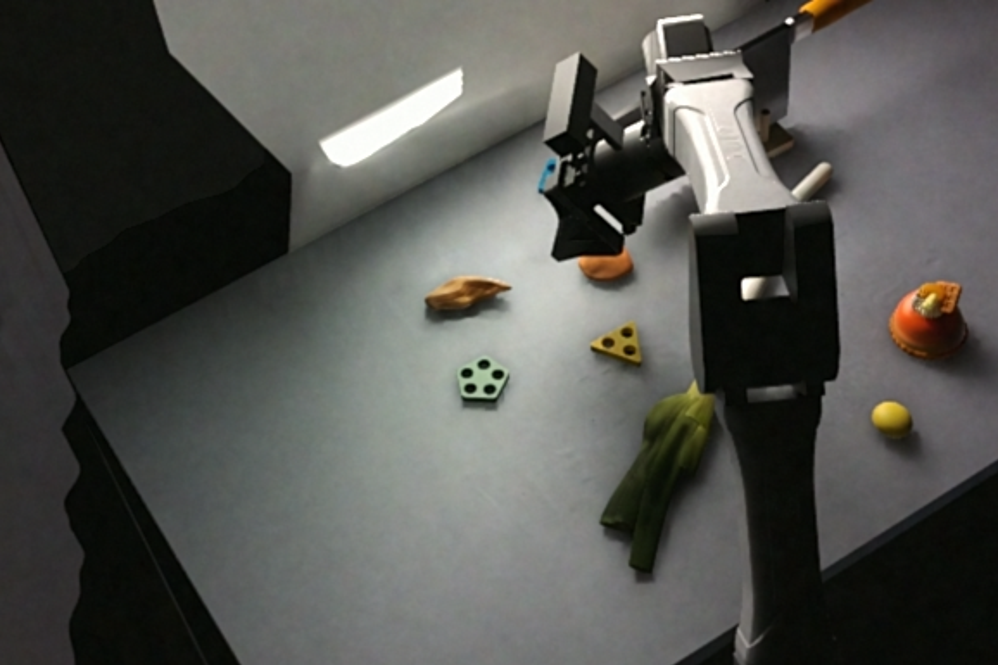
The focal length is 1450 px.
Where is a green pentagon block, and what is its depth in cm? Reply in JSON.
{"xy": [477, 382], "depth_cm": 137.0}
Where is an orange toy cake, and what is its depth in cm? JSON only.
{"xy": [928, 322], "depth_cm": 130.2}
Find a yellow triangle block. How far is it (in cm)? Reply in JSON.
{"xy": [622, 346], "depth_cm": 137.2}
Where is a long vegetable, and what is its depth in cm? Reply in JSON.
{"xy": [641, 498], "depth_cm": 126.0}
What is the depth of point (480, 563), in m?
1.262
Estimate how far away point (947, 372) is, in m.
1.314
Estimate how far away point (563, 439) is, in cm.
132.8
